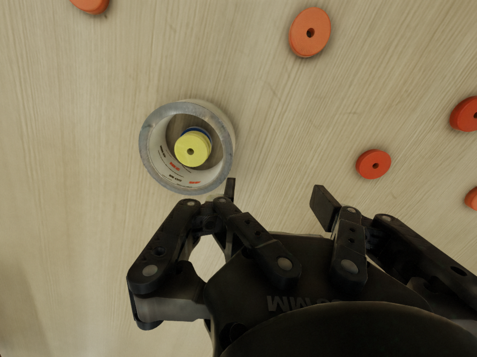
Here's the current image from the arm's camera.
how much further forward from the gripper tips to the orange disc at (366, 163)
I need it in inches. 2.5 in
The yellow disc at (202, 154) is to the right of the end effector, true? no
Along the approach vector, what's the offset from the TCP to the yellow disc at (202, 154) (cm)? 4.5 cm
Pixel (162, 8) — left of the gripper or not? yes
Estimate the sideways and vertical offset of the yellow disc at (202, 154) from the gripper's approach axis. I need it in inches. left by 2.7 in, up by 0.7 in
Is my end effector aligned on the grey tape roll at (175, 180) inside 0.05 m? no
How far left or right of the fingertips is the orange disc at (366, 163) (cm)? right by 12.2 cm
